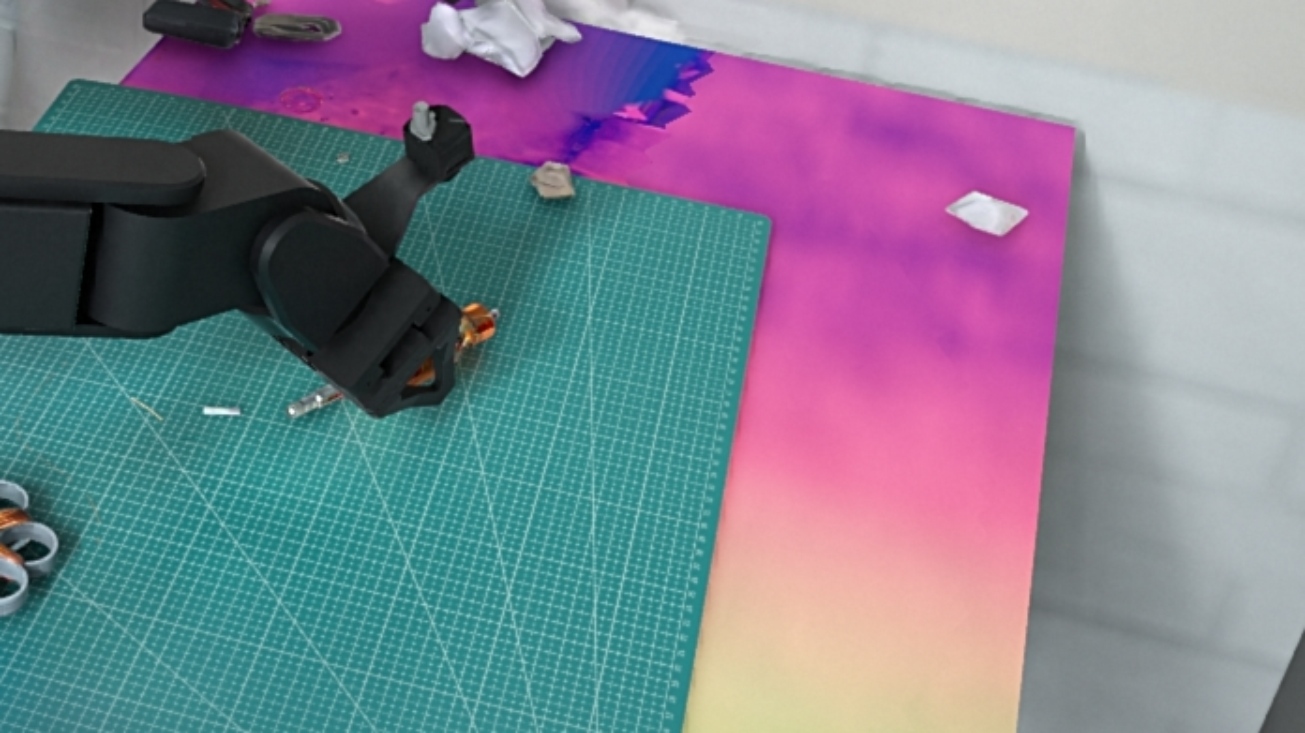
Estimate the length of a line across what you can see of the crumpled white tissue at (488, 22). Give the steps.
Physical size ≈ 10.1 cm
Opposite edges: (431, 10), (573, 41)
Size in pixels = √((573 − 431)² + (41 − 10)²) = 145 px
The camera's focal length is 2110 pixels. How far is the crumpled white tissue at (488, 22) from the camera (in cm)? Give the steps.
Depth = focal length × physical size ÷ size in pixels = 2110 × 10.1 ÷ 145 = 147.0 cm
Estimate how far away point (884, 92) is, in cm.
142.8
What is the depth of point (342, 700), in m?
0.916
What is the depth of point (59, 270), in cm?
88.3
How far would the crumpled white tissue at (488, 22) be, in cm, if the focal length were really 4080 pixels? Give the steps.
Depth = focal length × physical size ÷ size in pixels = 4080 × 10.1 ÷ 145 = 284.2 cm
